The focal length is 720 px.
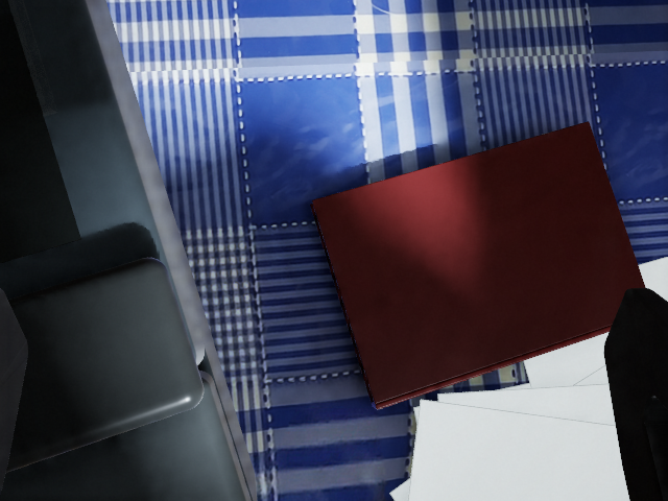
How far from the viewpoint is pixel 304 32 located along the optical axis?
0.369 meters

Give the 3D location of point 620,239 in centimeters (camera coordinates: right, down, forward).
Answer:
(14.5, -0.6, 36.5)

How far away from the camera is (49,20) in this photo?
0.666ft

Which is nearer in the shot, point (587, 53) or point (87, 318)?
point (87, 318)

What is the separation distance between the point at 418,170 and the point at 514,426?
0.442 feet

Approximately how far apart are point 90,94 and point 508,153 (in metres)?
0.224

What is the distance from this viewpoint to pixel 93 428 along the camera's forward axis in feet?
0.595

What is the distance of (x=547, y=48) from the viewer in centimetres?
38.5

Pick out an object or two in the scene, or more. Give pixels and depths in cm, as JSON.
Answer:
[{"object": "paper sheet", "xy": [527, 402], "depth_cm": 35.9}, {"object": "red notebook", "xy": [471, 269], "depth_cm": 35.4}]

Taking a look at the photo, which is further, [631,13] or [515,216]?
[631,13]

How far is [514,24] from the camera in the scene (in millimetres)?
384

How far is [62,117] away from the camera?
7.91 inches

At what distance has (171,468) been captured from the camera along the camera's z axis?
0.209 meters

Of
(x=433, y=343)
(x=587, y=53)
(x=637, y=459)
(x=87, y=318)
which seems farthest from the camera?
(x=587, y=53)

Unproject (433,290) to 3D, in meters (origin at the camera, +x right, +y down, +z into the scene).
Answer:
(0.048, 0.020, 0.350)

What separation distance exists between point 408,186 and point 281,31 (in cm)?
10.3

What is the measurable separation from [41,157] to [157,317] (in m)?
0.057

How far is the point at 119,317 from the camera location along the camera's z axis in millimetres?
185
